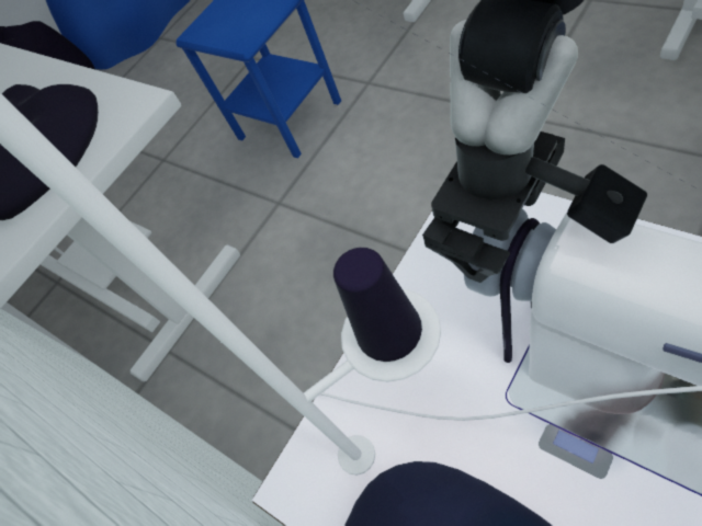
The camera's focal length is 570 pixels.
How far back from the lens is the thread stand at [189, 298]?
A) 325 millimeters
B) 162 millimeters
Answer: A) 325 millimeters
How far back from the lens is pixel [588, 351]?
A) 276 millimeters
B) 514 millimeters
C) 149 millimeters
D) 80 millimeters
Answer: B) 514 millimeters
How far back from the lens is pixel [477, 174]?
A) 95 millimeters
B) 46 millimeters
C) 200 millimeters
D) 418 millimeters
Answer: D) 418 millimeters
